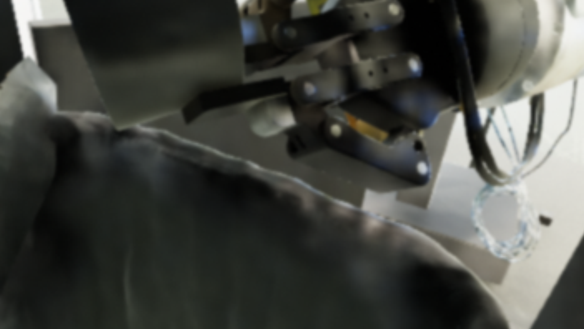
[INFO] the spot at pixel (217, 180) z distance from camera: 304 millimeters.
[INFO] sensor-to-spot at pixel (37, 132) distance: 332 millimeters.
[INFO] farther from viewpoint the spot at pixel (280, 12) vs the spot at pixel (491, 203): The spot at pixel (491, 203).
[INFO] more distant: the spot at pixel (29, 153) or the spot at pixel (175, 323): The spot at pixel (175, 323).
[INFO] range to the spot at pixel (328, 166): 211 millimeters.
[INFO] dist the spot at pixel (217, 180) to the spot at pixel (280, 12): 137 millimeters.
[INFO] the spot at pixel (491, 203) to the spot at pixel (37, 132) dist: 1150 millimeters.
[INFO] est. distance the spot at pixel (29, 153) to the spot at pixel (328, 166): 221 millimeters.
